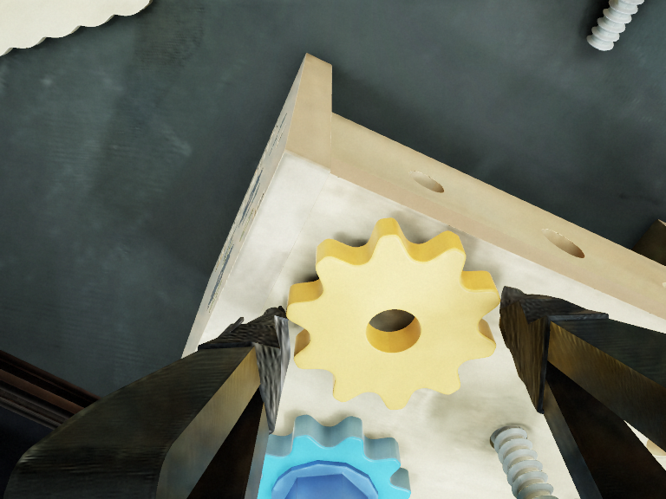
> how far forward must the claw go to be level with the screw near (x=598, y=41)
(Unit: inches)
4.9 in
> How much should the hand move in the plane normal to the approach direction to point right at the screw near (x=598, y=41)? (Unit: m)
0.094 m to the right and 0.045 m up
